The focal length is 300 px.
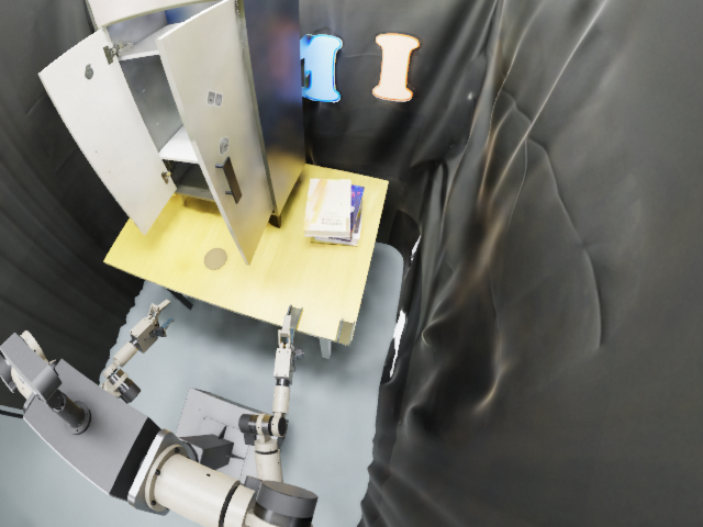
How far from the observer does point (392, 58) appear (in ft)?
3.121

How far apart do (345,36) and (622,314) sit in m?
1.131

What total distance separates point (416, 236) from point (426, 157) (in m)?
0.575

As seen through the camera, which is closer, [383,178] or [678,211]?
[678,211]

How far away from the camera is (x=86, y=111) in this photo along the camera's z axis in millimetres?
540

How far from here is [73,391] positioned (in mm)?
388

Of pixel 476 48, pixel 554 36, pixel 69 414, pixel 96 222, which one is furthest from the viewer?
pixel 96 222

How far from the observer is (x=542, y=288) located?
525 millimetres

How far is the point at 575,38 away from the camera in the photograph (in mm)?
374

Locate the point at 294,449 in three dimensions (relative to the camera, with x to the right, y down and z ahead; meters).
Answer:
(-0.308, 1.013, 1.416)

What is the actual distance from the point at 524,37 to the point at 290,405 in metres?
1.854

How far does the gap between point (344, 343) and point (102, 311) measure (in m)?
1.577

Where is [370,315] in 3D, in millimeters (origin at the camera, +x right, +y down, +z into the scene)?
(117, 317, 1819)

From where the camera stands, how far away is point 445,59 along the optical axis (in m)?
0.949

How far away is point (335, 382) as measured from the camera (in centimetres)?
161.5

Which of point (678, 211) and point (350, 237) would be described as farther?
point (350, 237)

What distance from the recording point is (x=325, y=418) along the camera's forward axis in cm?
151.3

